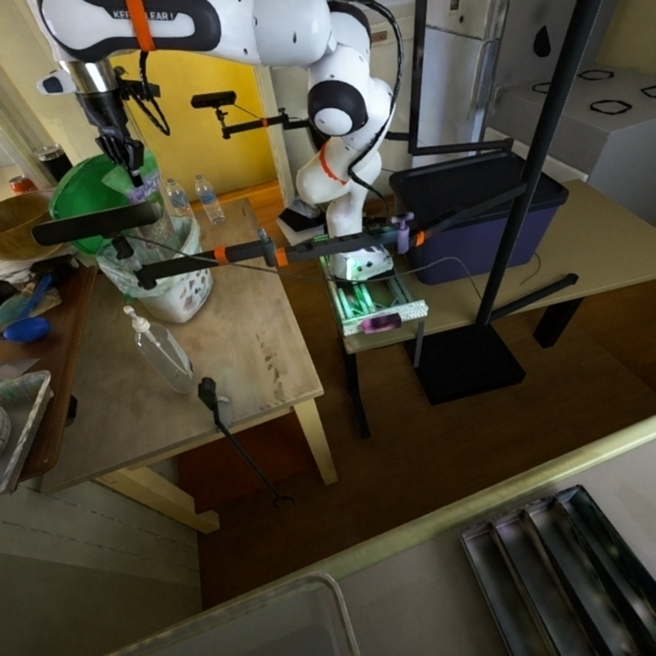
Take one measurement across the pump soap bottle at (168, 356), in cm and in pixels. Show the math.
Physical size ≈ 7.1 cm
Opposite edges: (154, 368), (180, 348)
Size in the image = √((180 - 154)² + (368 - 348)²) = 33 px
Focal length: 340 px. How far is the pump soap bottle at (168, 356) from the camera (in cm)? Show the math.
Depth = focal length × physical size / size in the image = 340 × 7.1 / 33 = 73.2 cm
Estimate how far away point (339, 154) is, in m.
0.79
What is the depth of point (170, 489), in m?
1.14
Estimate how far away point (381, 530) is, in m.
1.38
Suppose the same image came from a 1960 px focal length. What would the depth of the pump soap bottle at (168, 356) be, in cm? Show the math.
Depth = focal length × physical size / size in the image = 1960 × 7.1 / 33 = 421.7 cm
